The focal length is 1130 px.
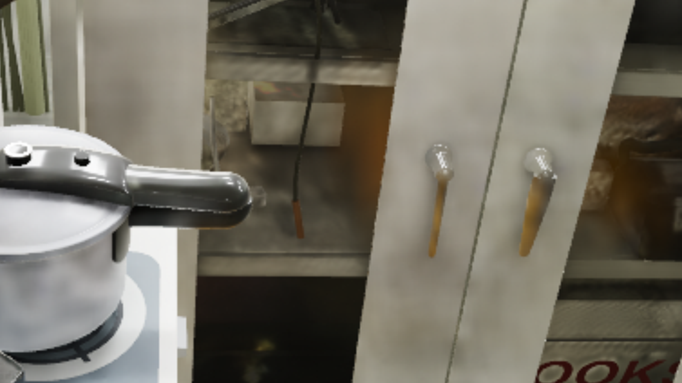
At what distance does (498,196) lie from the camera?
48.93 inches

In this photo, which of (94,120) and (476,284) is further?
(476,284)

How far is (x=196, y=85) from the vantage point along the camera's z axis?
3.688ft

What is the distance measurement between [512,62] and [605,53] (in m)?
0.096

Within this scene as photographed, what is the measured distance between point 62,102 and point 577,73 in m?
0.521

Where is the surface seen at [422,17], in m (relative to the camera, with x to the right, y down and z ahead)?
(0.080, -0.171, 1.110)

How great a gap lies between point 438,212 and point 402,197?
0.166ft

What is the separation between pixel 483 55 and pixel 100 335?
57.5 centimetres

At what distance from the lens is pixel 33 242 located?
2.066 ft

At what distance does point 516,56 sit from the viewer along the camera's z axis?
3.763 feet

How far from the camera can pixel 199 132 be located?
1155 millimetres

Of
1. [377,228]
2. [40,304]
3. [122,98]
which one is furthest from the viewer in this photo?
[377,228]

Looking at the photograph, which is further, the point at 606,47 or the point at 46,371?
the point at 606,47

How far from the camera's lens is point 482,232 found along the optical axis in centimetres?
126.9

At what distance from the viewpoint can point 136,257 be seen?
76.4 cm

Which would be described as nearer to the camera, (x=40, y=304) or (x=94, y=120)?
(x=40, y=304)

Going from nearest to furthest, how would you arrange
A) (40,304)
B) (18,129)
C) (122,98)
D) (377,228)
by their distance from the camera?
(40,304) < (18,129) < (122,98) < (377,228)

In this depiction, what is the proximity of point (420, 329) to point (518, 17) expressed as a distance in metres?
0.410

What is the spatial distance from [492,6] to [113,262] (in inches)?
22.19

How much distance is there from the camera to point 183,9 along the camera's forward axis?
1.077 m

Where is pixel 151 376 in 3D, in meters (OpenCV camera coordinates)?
(-0.112, 0.110, 0.676)

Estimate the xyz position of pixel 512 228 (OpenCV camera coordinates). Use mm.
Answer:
(193, 42, 1271)

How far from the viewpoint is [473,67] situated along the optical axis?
3.768ft
